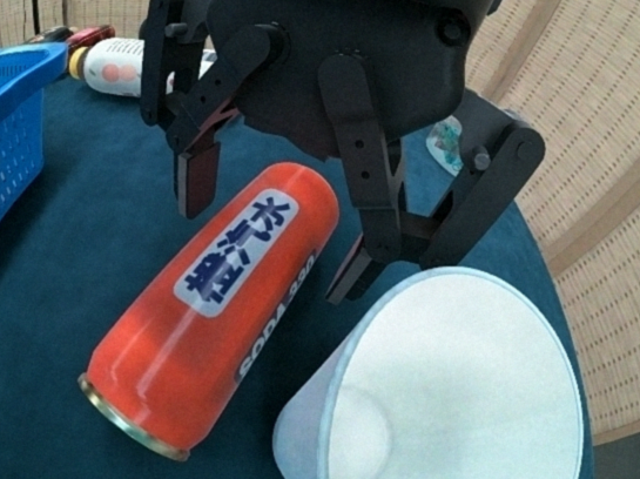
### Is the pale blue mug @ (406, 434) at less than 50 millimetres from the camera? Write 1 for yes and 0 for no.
0

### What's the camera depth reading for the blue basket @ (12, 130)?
Approximately 98 millimetres.

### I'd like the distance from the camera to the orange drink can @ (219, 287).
96 millimetres from the camera.

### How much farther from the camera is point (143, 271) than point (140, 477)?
62 millimetres, approximately.

